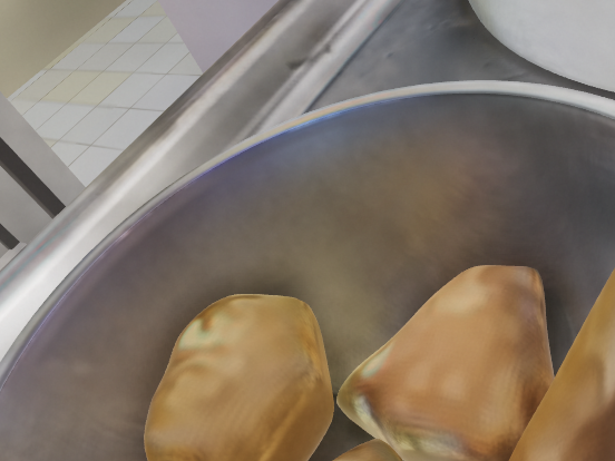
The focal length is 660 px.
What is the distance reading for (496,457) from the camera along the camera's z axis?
155mm

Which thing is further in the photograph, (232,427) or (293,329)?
(293,329)

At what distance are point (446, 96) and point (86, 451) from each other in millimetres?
131

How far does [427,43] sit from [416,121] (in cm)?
18.7

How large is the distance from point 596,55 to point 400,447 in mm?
178

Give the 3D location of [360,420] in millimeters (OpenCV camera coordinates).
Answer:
(16, 55, 191)

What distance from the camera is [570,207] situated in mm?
172

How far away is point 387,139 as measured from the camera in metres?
0.19

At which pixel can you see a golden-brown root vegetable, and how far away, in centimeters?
[210,438], 16.0 centimeters

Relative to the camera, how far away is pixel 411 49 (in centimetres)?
36.0

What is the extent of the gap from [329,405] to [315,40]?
9.99 inches

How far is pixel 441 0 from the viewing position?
385 mm

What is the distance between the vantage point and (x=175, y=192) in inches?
7.63

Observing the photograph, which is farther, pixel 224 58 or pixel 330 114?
pixel 224 58

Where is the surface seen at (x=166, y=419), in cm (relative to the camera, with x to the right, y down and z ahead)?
(-3.3, 4.5, 16.3)

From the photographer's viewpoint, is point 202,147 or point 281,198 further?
point 202,147

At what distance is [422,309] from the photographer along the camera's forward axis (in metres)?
0.19

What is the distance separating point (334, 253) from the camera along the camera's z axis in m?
0.21
